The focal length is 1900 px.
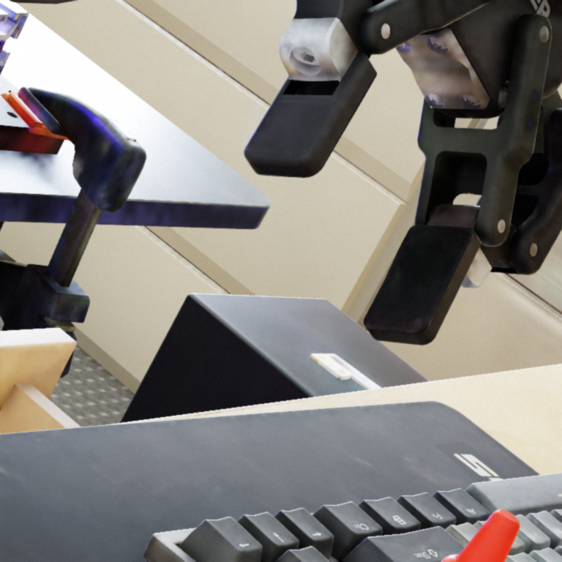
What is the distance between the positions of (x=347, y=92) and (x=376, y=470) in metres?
0.276

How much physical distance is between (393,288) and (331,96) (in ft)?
0.246

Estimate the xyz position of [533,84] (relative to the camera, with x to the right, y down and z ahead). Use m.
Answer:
(0.073, -0.057, 0.546)

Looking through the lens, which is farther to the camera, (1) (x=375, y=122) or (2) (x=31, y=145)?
(1) (x=375, y=122)

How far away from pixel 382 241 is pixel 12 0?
129.5 centimetres

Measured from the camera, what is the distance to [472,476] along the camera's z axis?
0.780 meters

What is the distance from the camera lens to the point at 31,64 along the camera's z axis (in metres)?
1.119

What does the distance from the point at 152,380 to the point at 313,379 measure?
163 millimetres

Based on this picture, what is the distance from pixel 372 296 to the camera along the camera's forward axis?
97.93 inches

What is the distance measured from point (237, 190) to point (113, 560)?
547mm

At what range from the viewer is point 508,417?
2.889ft

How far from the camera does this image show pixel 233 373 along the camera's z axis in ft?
5.615

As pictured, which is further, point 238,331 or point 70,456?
point 238,331

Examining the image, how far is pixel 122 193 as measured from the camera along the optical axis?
92.9 centimetres

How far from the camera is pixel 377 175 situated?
97.19 inches

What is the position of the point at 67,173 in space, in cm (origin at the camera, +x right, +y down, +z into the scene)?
(-11.0, -5.6, 97.8)

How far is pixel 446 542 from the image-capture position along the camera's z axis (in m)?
0.626

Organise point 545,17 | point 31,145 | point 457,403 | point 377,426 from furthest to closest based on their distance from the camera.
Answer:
point 31,145, point 457,403, point 377,426, point 545,17

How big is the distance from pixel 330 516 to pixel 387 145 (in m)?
1.867

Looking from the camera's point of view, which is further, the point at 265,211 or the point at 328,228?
the point at 328,228

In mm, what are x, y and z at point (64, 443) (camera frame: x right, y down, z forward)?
(-71, 53, 624)

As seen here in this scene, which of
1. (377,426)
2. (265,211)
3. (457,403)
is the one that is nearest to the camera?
(377,426)

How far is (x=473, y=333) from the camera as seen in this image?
238.1 cm
